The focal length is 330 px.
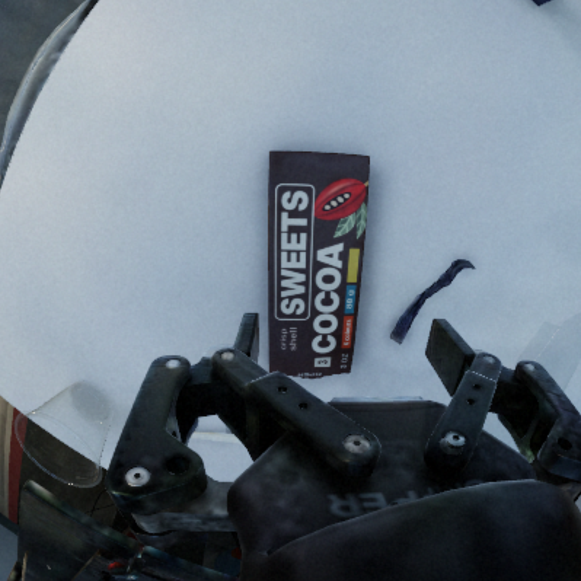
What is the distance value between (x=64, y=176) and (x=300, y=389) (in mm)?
249

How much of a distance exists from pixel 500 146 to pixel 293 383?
247mm

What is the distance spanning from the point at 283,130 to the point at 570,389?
1.393 ft

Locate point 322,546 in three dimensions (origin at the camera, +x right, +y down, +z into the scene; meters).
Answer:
(0.005, 0.035, 0.036)

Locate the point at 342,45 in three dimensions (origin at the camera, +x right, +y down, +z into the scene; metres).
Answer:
(0.037, -0.172, 0.187)

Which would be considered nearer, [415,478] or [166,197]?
[415,478]

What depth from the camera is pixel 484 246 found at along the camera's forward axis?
237 mm

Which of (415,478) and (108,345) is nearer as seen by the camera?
(415,478)

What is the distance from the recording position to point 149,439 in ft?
0.23

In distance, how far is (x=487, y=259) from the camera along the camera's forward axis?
0.24m

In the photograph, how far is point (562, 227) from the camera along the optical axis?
0.23m

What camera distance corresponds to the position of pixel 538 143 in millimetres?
206

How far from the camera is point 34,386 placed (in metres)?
0.28

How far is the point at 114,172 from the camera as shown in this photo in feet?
0.70

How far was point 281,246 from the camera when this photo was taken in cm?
21.6

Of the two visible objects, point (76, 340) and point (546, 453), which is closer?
point (546, 453)

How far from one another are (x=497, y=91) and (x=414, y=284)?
0.18 metres
